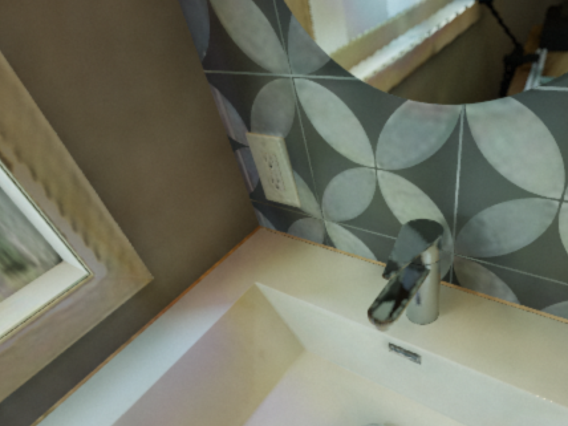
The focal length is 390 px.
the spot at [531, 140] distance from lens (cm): 37
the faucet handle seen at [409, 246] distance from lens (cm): 41
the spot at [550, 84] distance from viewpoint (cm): 33
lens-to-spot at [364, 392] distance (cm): 56
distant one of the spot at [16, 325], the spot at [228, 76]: spot at [228, 76]
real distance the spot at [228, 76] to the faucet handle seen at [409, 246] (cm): 37
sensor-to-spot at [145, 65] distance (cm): 57
